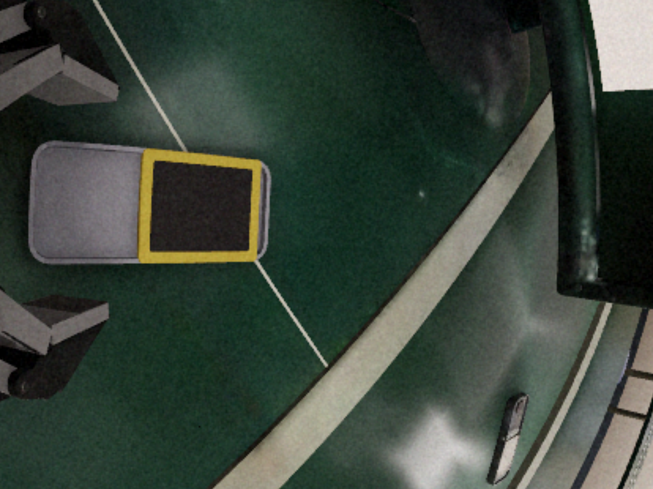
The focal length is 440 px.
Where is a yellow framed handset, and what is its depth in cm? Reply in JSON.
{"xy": [79, 213], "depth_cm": 16.6}
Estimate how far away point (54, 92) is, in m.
0.127
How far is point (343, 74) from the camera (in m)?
0.257
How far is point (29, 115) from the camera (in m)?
0.157
